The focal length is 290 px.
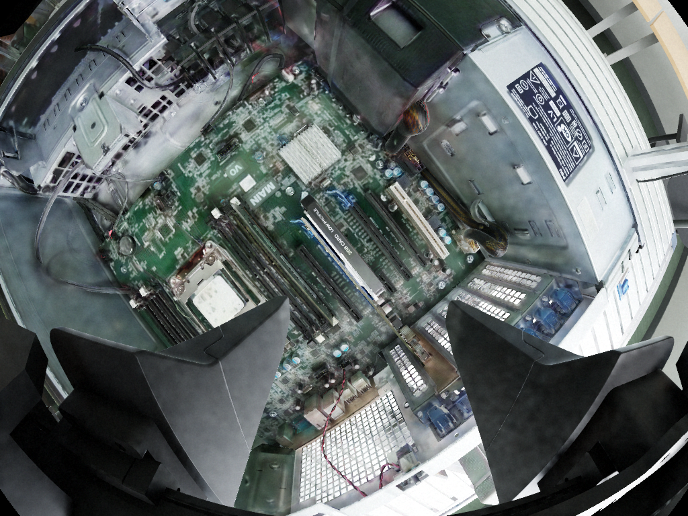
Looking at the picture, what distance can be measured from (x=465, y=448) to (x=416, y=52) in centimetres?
22.7

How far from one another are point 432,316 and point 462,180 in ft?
0.43

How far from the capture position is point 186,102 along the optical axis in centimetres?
24.4

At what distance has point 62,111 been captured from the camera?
0.487ft

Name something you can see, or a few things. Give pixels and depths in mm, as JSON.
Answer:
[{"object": "graphics card", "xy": [367, 277], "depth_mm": 198}, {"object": "silver cpu chip", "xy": [224, 302], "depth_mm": 252}, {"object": "installed ram stick", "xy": [248, 219], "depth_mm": 234}]

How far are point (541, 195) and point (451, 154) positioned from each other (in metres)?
0.08

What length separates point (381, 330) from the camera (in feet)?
0.90

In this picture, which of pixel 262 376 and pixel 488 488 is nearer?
pixel 262 376

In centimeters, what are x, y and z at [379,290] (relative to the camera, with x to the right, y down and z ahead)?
(2.6, 2.4, 20.8)

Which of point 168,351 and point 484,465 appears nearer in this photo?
point 168,351

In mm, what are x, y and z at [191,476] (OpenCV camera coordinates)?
(-34, 48, 43)

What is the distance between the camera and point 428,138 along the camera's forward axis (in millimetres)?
218

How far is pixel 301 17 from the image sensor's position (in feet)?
0.69

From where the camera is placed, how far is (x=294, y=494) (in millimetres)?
184

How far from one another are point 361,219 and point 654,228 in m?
0.64

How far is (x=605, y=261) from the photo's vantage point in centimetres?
13.3

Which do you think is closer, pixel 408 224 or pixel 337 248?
pixel 337 248

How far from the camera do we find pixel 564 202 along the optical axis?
0.13 m
